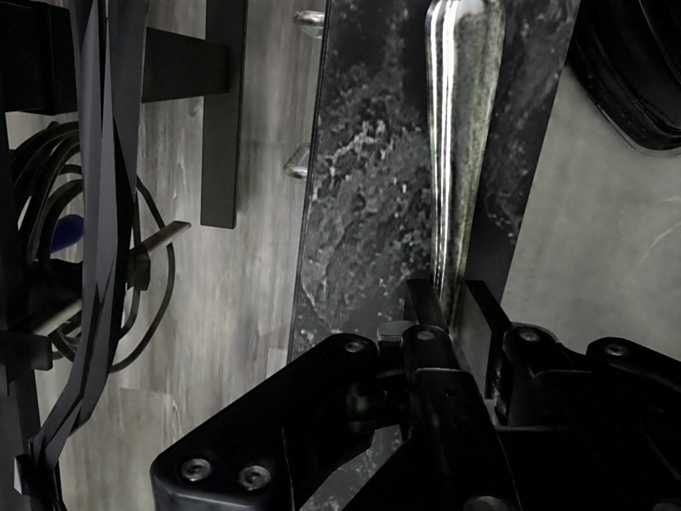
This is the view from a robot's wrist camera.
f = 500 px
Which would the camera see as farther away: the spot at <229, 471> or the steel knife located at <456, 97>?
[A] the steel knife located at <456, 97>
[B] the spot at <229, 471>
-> [A] the steel knife located at <456, 97>
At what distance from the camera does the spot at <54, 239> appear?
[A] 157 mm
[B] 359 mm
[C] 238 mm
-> [B] 359 mm
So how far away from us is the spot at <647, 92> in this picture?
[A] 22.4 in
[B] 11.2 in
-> [B] 11.2 in
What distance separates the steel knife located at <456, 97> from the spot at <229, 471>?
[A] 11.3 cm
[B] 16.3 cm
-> [A] 11.3 cm
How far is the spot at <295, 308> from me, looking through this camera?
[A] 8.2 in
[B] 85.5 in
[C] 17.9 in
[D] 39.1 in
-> [A] 8.2 in
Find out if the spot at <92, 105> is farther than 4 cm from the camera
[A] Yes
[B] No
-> [A] Yes
